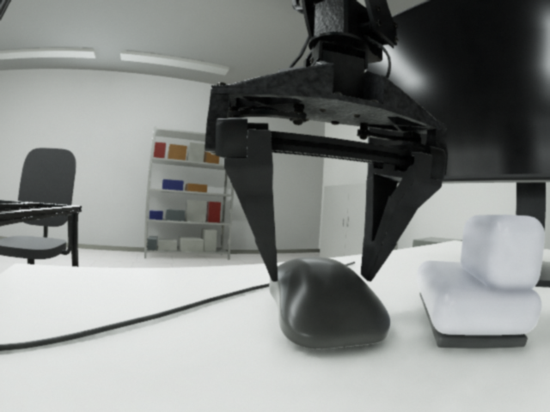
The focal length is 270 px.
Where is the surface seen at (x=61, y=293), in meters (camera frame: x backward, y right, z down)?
(-0.139, -0.151, 0.062)

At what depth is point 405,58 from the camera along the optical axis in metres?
0.415

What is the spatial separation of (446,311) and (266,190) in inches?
4.52

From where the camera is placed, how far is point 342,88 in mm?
144

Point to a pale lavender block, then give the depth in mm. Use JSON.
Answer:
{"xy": [508, 264], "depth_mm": 100}

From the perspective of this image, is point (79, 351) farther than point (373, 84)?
No

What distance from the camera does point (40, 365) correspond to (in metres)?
0.064

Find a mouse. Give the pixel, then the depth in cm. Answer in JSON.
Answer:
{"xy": [340, 311], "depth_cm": 12.7}

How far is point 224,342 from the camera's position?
123 millimetres

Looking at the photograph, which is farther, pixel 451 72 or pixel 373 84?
pixel 451 72

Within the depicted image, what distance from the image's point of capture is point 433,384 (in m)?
0.081

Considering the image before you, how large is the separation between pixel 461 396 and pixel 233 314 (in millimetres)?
138

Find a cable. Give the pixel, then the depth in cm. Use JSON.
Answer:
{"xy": [63, 338], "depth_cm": 8.6}

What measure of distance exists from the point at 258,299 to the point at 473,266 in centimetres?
15.5

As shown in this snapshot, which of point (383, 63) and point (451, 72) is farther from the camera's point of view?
point (383, 63)

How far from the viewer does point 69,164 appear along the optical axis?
1471mm

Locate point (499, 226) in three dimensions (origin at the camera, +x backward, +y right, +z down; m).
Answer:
(-0.107, 0.120, 0.011)

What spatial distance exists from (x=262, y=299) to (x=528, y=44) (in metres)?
0.494

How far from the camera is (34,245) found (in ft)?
3.562

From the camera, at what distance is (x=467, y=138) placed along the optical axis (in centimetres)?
32.3
